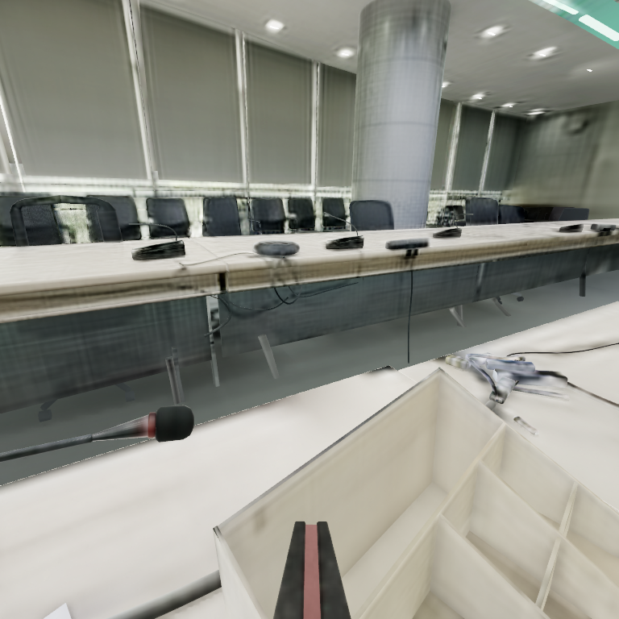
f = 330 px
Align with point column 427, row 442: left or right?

right

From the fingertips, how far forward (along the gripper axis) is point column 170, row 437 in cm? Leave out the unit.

14.6

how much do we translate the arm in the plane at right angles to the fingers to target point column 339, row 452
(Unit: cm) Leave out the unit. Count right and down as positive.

+1.8, -1.3

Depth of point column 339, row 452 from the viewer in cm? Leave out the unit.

20.8

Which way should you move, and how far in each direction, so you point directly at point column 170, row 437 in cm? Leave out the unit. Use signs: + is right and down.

-11.6, -0.5

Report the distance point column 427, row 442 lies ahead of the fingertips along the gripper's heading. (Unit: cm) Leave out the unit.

17.7

